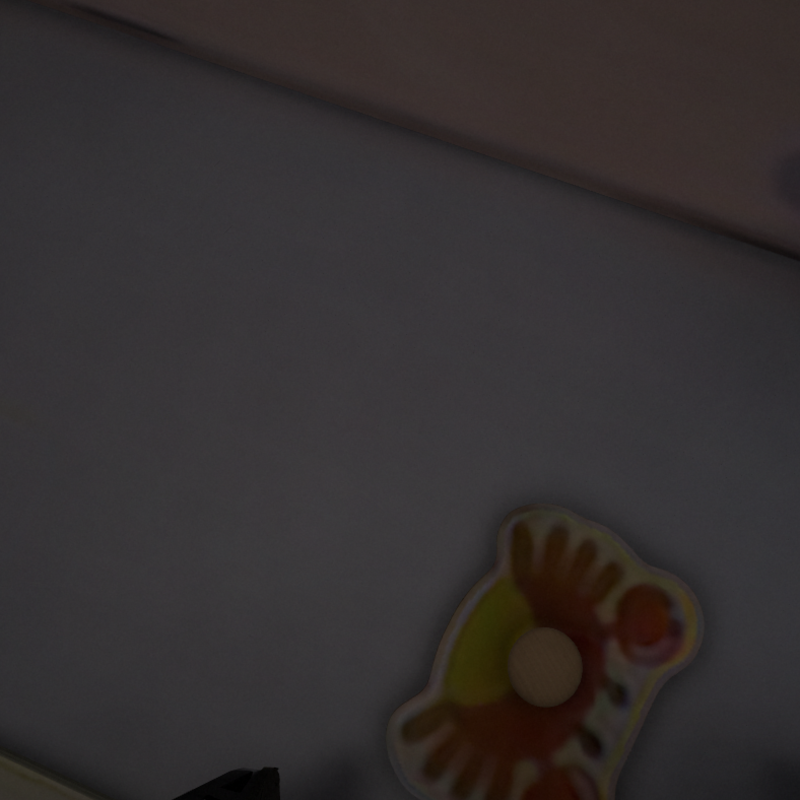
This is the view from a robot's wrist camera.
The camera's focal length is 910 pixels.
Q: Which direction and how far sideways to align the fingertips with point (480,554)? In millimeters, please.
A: 8 mm to the left
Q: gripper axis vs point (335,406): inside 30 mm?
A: no
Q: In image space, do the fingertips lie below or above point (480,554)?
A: below
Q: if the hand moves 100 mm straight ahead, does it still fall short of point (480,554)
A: no
